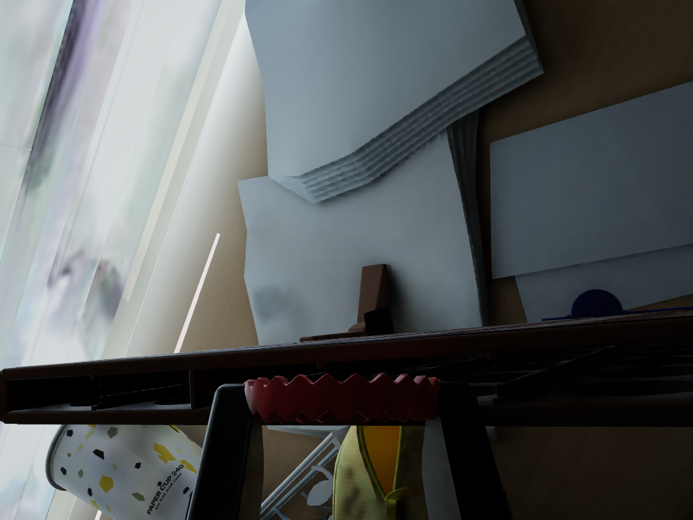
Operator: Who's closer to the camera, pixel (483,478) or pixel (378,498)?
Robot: Of pixel (483,478) and pixel (378,498), the shallower in depth is pixel (483,478).
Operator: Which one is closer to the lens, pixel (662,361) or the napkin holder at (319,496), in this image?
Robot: In the depth comparison of pixel (662,361) and the napkin holder at (319,496), the closer one is pixel (662,361).
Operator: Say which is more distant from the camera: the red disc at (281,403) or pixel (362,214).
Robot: Given the red disc at (281,403) and pixel (362,214), the farther one from the lens is pixel (362,214).
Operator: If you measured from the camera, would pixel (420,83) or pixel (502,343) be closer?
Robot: From the camera's viewpoint, the closer of pixel (420,83) and pixel (502,343) is pixel (502,343).
